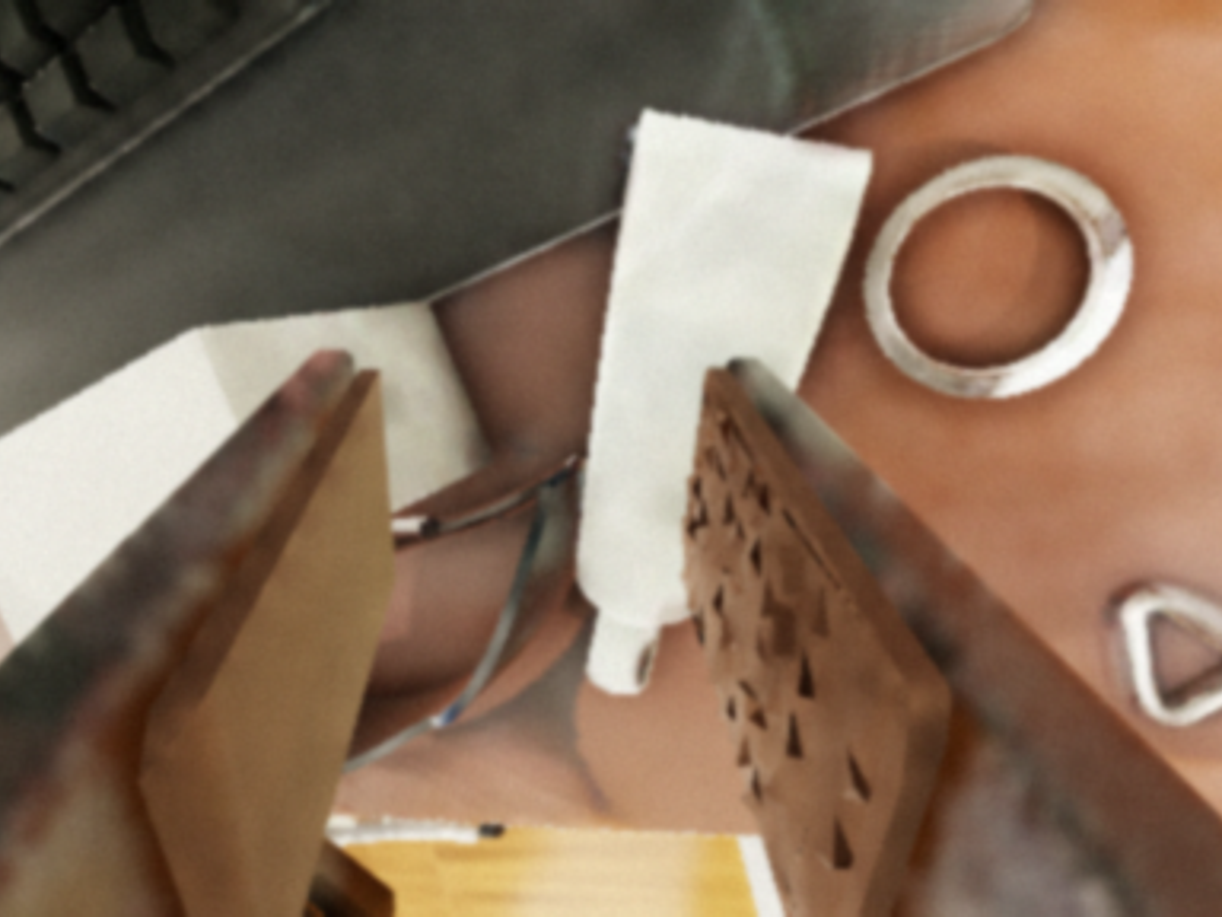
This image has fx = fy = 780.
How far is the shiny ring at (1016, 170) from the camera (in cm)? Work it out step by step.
Physical size ≈ 4.4 cm
Opposite edges: (999, 156), (999, 394)
Size in pixels = 394 - 156 = 238 px
Distance = focal length × physical size / size in pixels = 780 × 4.4 / 238 = 14.4 cm
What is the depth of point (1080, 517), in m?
0.163
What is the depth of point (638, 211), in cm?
16.8
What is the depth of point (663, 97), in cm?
16.3
